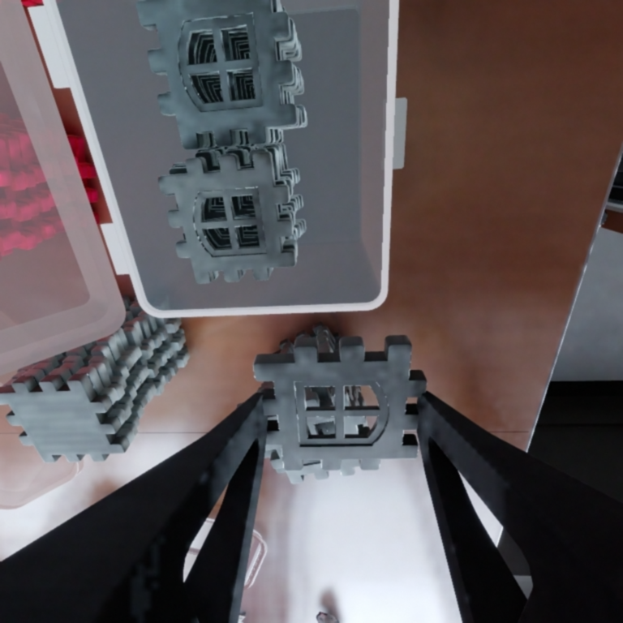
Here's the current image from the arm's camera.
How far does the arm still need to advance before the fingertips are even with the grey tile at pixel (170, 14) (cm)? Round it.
6 cm
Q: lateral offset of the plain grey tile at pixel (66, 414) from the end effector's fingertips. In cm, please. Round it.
13 cm left
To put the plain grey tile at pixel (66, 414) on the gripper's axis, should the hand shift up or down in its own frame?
down
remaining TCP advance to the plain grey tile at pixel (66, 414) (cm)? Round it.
3 cm
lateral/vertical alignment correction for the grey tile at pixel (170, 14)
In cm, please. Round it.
6 cm left / 12 cm up
